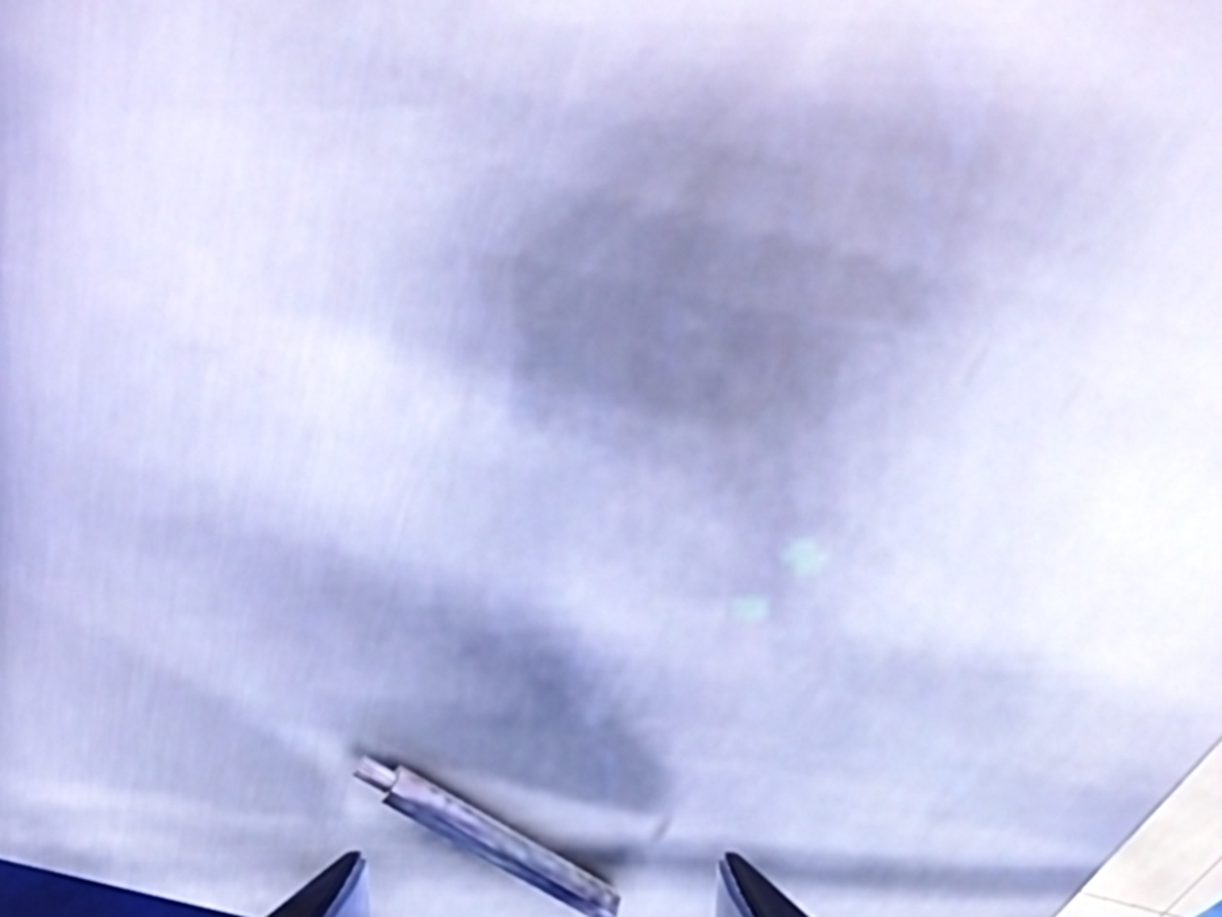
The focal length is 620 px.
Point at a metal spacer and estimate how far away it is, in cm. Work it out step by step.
Location: (524, 866)
Edges: (356, 764), (616, 913)
Size in pixels = sqrt((616 - 356)^2 + (913 - 764)^2) = 300 px
Physical size ≈ 4.8 cm
Depth = focal length * physical size / size in pixels = 620 * 4.8 / 300 = 9.9 cm
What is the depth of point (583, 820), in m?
0.097
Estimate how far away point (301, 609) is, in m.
0.083
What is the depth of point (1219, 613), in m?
0.084
